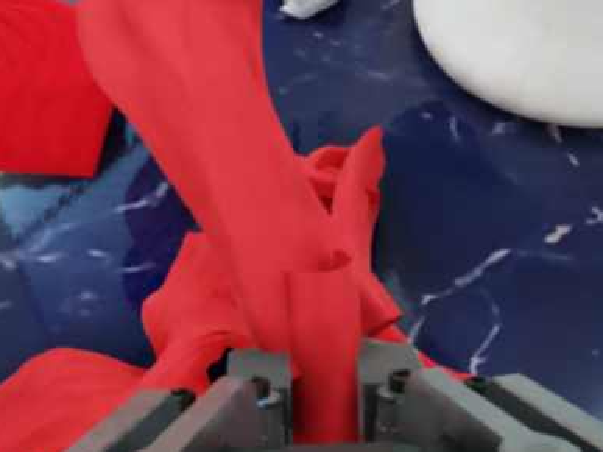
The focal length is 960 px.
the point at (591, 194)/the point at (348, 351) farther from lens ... point at (591, 194)
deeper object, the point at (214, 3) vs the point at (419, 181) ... point at (419, 181)
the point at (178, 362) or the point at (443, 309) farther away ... point at (443, 309)
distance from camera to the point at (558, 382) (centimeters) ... 36.1
